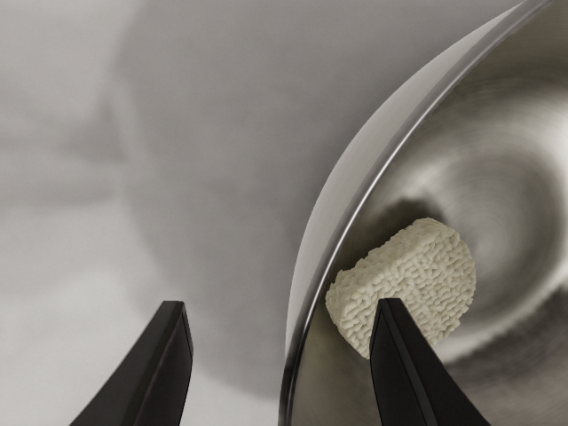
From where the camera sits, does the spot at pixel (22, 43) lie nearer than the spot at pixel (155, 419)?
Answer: no
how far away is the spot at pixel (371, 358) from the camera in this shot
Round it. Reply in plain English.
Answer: I'd say 13 centimetres.
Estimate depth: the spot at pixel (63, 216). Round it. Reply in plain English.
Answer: Looks like 17 centimetres.
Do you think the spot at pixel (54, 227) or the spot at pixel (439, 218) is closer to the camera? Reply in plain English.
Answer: The closer one is the spot at pixel (54, 227).
